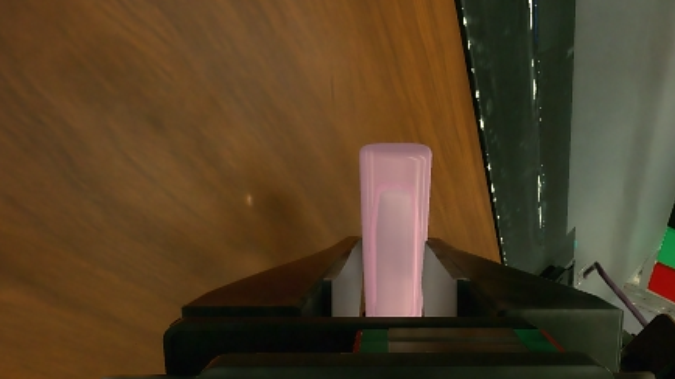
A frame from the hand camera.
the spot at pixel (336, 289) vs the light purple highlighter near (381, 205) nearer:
the spot at pixel (336, 289)
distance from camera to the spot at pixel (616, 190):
43.1 centimetres
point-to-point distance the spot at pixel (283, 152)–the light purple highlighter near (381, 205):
8.9 centimetres
